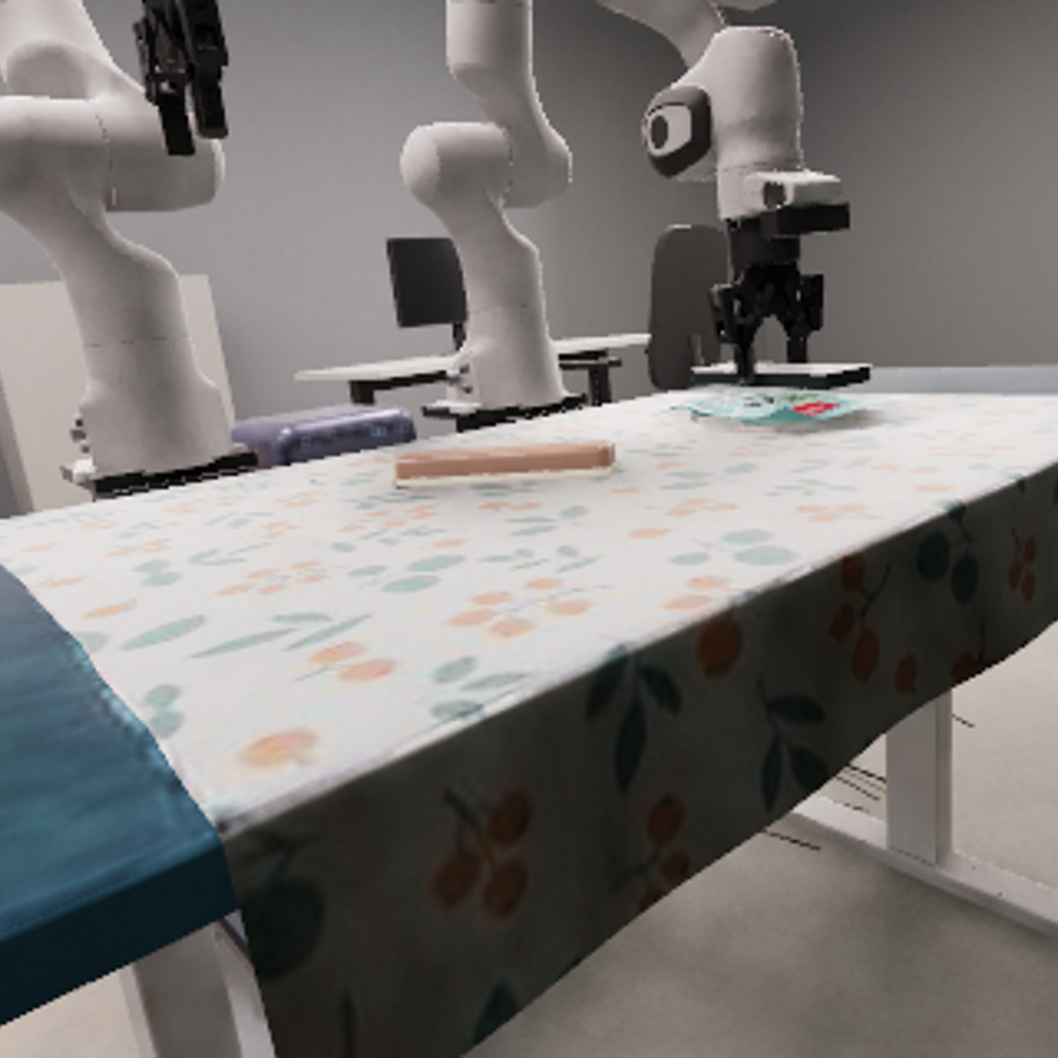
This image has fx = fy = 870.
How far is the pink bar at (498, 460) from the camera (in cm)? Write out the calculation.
Actual span ≈ 19.2 cm
Edges: (393, 467), (614, 453)
Apparent span = √((614 − 393)² + (467 − 453)²) = 221 px
Depth = focal length × actual span ÷ apparent span = 870 × 19.2 ÷ 221 = 75.6 cm
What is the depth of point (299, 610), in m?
0.443
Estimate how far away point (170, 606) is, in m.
0.472
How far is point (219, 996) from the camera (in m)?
0.577
